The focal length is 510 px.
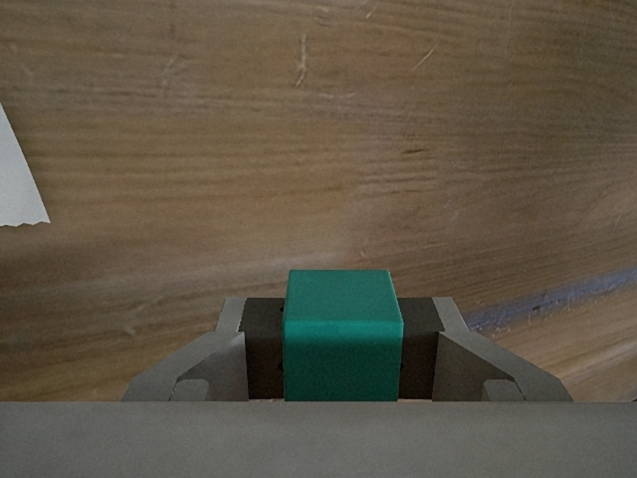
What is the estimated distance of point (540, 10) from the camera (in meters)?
0.29

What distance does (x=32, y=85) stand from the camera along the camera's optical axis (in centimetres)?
17.2

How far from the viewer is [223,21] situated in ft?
0.65

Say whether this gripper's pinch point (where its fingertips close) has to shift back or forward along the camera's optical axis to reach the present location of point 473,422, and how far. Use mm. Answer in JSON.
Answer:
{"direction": "back", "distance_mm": 58}

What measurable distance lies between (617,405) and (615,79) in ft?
1.19

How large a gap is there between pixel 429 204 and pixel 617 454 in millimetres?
246

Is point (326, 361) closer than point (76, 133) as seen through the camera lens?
Yes

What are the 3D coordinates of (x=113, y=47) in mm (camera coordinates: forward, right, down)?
(182, -73, -68)

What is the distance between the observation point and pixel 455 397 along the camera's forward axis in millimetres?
105

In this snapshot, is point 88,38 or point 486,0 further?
point 486,0

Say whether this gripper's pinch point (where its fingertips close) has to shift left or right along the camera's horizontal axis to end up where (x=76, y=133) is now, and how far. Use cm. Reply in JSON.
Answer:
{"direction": "left", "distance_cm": 9.2}

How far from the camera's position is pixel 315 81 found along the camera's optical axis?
0.23 metres

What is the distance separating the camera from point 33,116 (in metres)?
0.18

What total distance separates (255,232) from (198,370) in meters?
0.15

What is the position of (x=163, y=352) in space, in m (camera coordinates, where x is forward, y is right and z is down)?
(0.240, -0.073, 0.053)

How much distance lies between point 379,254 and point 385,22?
124mm

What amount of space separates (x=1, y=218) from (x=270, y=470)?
0.15m

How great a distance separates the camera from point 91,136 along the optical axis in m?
0.19

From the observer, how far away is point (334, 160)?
9.98 inches

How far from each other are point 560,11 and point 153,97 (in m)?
0.25

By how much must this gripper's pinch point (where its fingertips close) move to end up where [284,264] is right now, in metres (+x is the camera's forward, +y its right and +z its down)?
(0.133, -0.022, -0.007)

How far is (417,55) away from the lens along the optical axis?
258 millimetres

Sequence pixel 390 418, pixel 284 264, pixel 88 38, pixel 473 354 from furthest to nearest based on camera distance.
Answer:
1. pixel 284 264
2. pixel 88 38
3. pixel 473 354
4. pixel 390 418

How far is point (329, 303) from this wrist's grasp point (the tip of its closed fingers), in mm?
17

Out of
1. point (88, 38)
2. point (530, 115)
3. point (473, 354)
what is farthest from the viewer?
point (530, 115)

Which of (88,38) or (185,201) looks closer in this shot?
(88,38)

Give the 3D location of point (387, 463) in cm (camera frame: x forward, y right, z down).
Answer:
(6.2, 0.8, 2.7)
